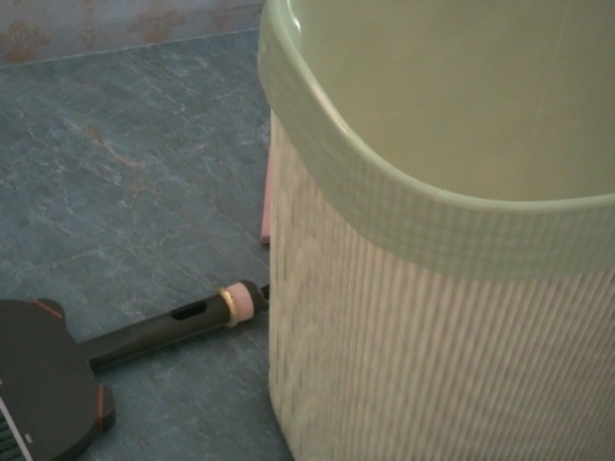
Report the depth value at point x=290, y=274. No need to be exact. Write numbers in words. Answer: twenty-eight inches
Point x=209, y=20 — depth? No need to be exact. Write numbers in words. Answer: fifty inches
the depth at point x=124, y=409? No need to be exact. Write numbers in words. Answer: thirty-two inches
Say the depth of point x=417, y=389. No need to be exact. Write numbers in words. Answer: twenty-five inches
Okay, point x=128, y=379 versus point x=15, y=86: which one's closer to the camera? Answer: point x=128, y=379
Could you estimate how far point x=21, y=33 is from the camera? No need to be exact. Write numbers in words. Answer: forty-seven inches
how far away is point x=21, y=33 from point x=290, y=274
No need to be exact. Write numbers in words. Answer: twenty-four inches
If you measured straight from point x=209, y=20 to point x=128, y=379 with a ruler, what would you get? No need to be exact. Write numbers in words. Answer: twenty-two inches
